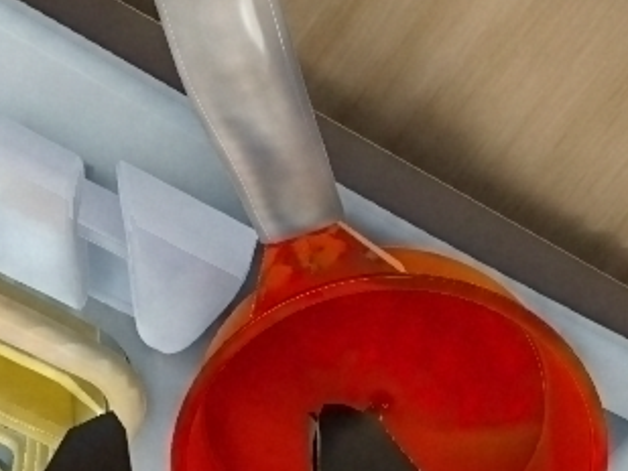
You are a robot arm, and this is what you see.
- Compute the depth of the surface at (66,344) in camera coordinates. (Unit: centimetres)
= 25.0
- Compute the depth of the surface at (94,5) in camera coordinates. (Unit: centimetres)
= 27.4
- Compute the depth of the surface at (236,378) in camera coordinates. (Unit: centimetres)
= 25.9
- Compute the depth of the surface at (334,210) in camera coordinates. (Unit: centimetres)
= 21.3
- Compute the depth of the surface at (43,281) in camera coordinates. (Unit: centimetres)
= 22.9
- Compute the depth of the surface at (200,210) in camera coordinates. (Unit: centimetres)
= 24.0
